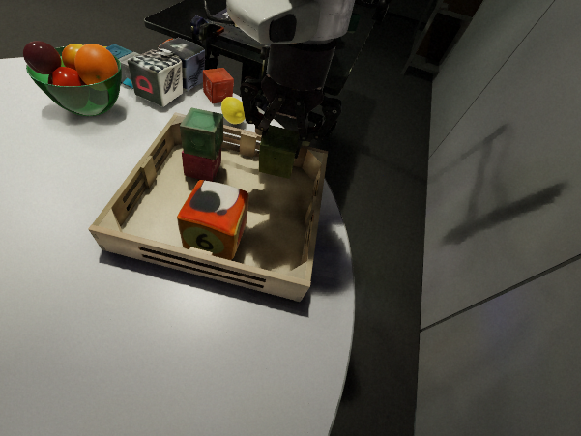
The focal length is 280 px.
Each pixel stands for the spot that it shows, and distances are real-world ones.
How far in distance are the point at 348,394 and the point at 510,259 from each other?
2.252 ft

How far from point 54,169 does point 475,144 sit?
5.367 ft

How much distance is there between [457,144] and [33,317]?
6.103 feet

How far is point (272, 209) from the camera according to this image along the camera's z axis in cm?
48.6

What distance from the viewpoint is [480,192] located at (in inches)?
47.45

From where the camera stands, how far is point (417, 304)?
1.29 metres

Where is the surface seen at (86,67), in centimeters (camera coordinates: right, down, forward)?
(-36.1, -26.5, 46.2)

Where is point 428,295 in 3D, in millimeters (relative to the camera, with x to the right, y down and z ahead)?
(583, 333, 1256)

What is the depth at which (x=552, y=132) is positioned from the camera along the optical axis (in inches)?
37.92

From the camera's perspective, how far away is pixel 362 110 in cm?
221.0

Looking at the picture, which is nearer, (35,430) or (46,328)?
(35,430)

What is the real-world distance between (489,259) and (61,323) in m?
1.15

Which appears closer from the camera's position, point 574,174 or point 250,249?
point 250,249

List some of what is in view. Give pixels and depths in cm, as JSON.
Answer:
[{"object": "multicoloured block", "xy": [198, 218], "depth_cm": 34.6}, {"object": "red-orange cube", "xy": [215, 80], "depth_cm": 61.1}, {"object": "green bowl", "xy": [75, 102], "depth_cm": 47.8}, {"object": "dark purple plum", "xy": [38, 59], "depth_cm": 44.4}, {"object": "green cube", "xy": [275, 159], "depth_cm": 42.7}, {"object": "magenta cube", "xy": [204, 165], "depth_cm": 46.7}]

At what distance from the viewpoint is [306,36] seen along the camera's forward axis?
0.28 metres

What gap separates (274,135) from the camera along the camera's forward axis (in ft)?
1.41

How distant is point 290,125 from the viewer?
6.268 ft

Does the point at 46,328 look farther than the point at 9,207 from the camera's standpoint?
No
